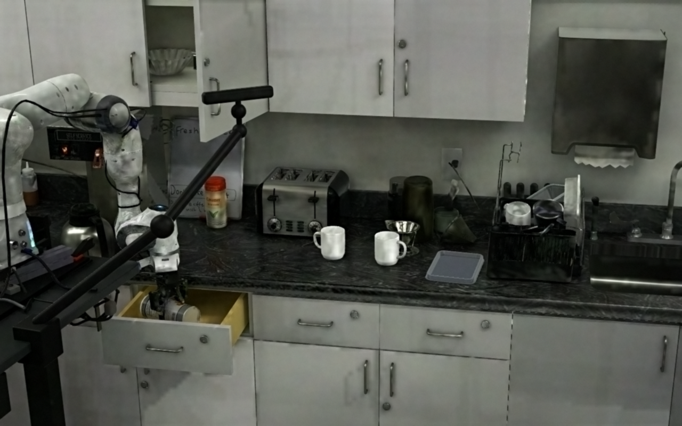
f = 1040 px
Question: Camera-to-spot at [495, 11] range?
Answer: Somewhere near 306 cm.

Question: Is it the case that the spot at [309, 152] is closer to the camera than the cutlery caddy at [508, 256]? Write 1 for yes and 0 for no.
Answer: 0

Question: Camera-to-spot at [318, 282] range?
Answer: Close to 316 cm.

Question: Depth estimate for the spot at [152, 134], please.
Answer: Its depth is about 349 cm.

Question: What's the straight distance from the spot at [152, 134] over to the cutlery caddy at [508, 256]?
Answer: It's about 126 cm.

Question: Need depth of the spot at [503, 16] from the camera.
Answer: Looks like 306 cm.

